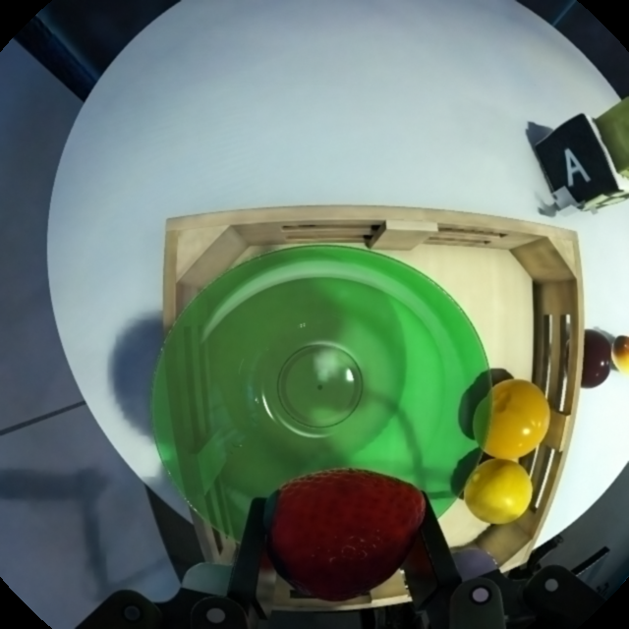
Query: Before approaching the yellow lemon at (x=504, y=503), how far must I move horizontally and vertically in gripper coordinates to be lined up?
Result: 12.7 cm to the right, 7.6 cm down.
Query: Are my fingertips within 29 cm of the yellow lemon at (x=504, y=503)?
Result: Yes.
